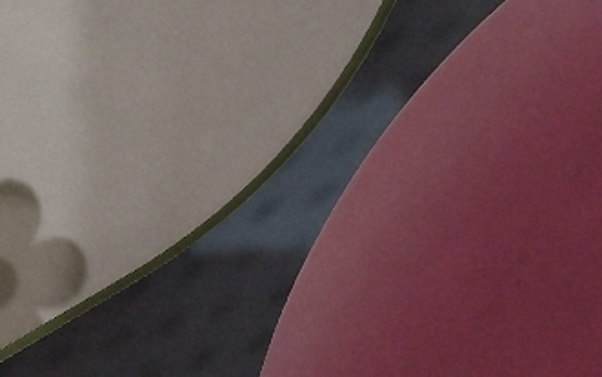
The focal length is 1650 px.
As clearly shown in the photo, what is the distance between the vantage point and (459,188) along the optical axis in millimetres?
82

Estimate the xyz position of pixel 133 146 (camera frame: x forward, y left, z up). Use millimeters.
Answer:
(137, 14, 3)

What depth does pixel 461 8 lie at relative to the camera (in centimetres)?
17.4

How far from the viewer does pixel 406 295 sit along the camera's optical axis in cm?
8.0

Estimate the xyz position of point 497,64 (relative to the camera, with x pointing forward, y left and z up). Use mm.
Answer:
(91, -11, 7)

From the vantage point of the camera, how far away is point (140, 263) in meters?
0.136

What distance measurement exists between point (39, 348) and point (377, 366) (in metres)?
0.102

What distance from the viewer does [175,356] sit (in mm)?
183

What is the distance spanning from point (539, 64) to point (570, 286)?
0.018m

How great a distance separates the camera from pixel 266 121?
13.5 cm

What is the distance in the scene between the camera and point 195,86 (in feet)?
0.446

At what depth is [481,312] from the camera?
0.243ft

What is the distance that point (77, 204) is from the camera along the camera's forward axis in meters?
0.136

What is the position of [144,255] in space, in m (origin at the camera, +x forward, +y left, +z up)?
(0.136, 0.013, -0.005)
